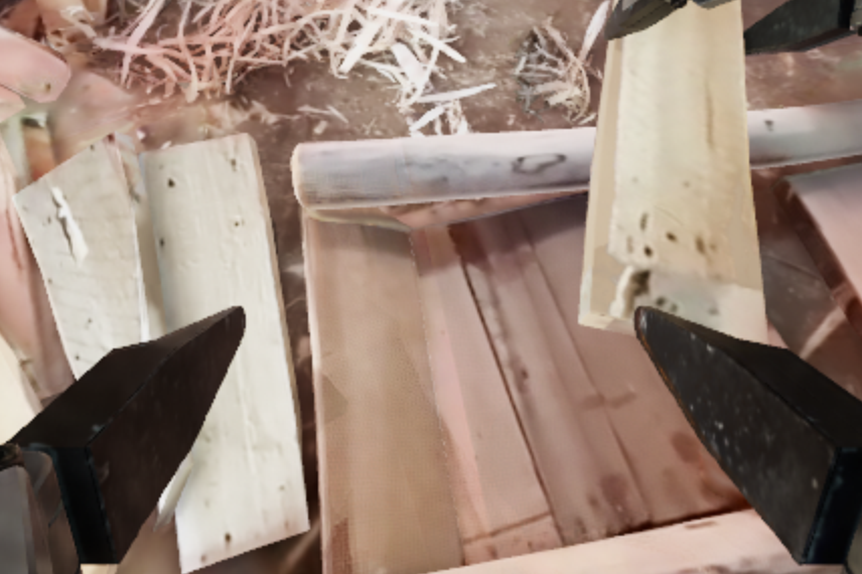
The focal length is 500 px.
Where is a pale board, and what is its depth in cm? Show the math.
Pixel: (260, 506)
Opposite edges: (204, 141), (246, 551)
Apparent size = sqrt((246 - 204)**2 + (551 - 141)**2) = 412 px
Physical size ~ 24.3 cm
Depth = focal length * physical size / apparent size = 500 * 24.3 / 412 = 29.5 cm
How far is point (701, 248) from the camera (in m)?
0.184
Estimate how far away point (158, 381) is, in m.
0.083
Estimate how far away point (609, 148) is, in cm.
20.8
